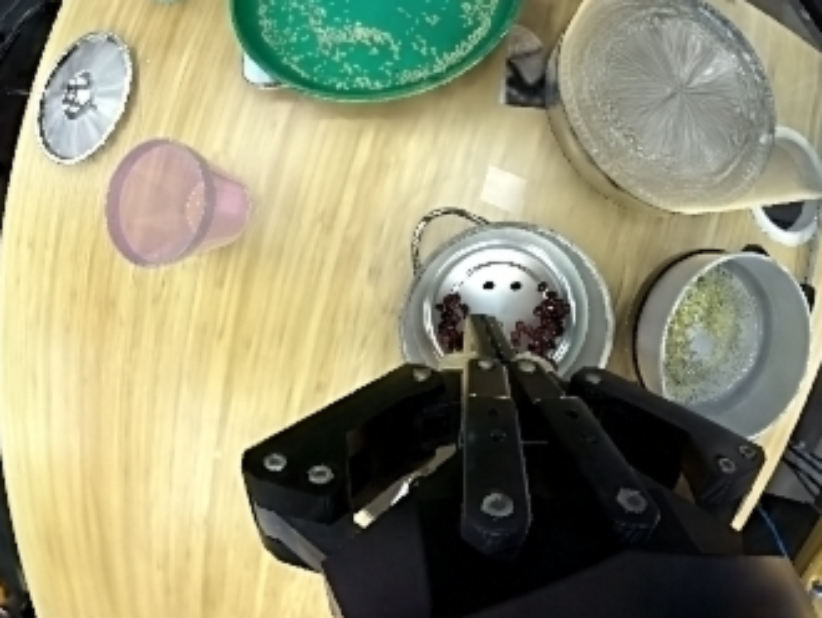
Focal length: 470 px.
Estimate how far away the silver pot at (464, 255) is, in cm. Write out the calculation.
Real size ≈ 12.3 cm
Edges: (411, 283), (612, 316)
Apparent size = √((612 − 411)² + (316 − 283)²) = 204 px
Distance from the camera = focal length × real size / apparent size = 470 × 12.3 / 204 = 28.3 cm
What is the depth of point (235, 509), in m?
0.36
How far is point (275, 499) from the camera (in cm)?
8.5
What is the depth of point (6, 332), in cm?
33.7
